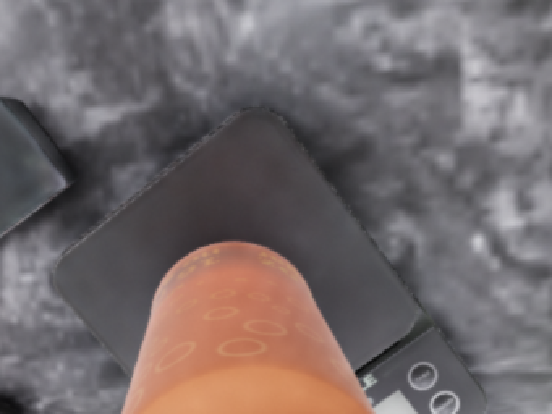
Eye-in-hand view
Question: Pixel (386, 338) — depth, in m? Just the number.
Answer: 0.320

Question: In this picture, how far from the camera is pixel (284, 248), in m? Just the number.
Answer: 0.311

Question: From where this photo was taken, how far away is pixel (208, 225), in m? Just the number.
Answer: 0.307

